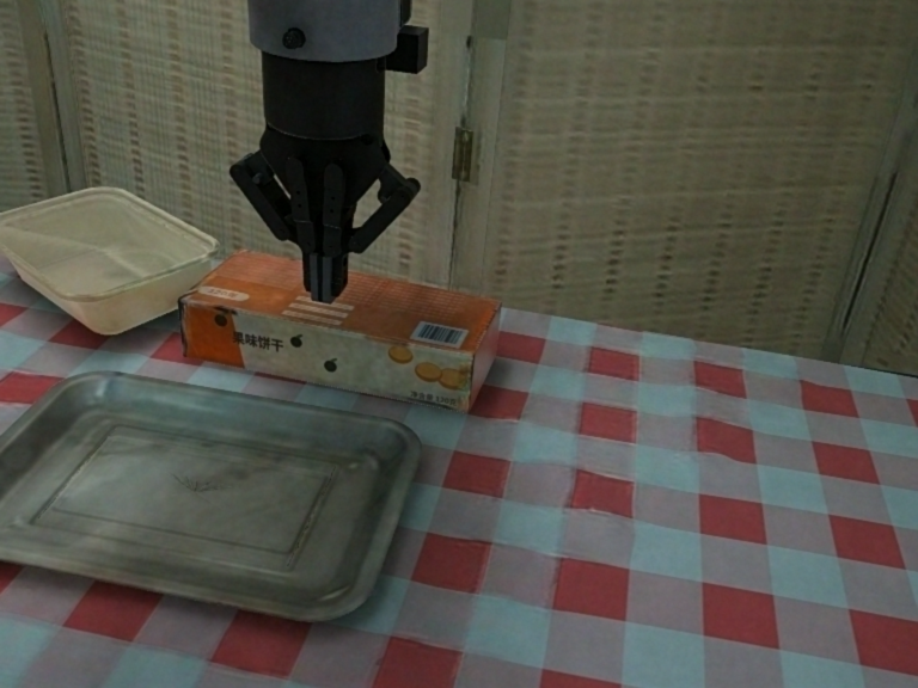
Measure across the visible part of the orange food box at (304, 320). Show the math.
Actual span: about 23.4 cm
Edge pixels: (180, 296), (494, 359)
Apparent span = sqrt((494 - 180)^2 + (359 - 296)^2) = 320 px
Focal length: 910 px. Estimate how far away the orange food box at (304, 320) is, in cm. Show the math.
Depth = focal length * actual span / apparent span = 910 * 23.4 / 320 = 66.5 cm
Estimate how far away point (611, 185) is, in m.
0.902
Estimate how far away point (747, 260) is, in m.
0.988
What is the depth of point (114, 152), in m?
0.999
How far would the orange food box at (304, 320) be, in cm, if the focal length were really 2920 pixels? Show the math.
Depth = focal length * actual span / apparent span = 2920 * 23.4 / 320 = 213.5 cm
